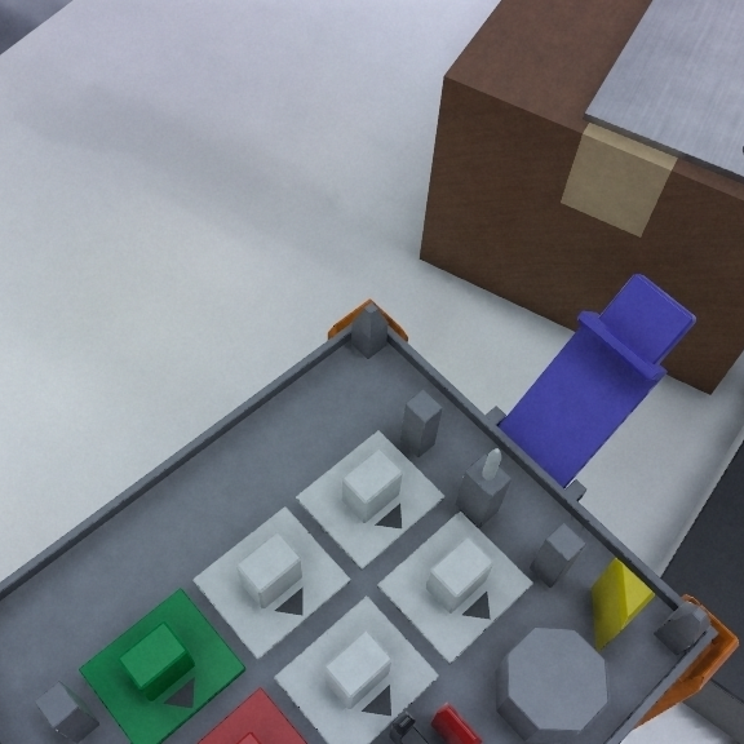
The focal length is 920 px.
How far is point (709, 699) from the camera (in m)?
0.347
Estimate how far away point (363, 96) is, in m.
0.528
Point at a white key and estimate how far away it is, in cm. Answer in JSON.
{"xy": [448, 578], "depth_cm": 23.4}
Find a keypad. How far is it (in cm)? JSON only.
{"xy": [549, 672], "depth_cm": 22.2}
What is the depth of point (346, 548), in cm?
25.3
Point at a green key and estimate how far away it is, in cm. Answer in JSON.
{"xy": [173, 642], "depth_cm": 22.4}
